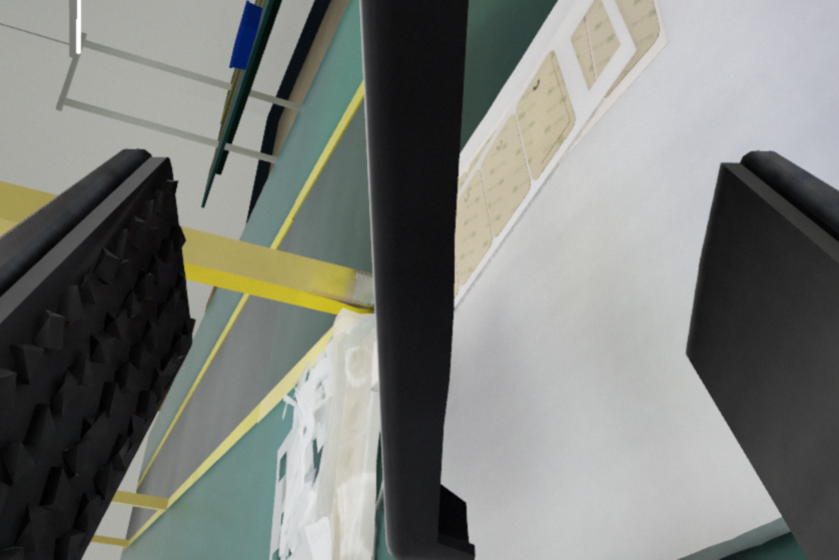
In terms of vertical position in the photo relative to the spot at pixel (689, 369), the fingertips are further up.
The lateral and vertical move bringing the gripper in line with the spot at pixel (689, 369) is 116 mm to the right and 139 mm down.
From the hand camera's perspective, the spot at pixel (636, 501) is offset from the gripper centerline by 200 mm down.
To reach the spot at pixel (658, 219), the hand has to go right.
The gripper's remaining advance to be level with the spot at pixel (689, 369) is 204 mm.
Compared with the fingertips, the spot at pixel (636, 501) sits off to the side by 100 mm to the right.
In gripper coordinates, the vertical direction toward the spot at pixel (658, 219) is down.
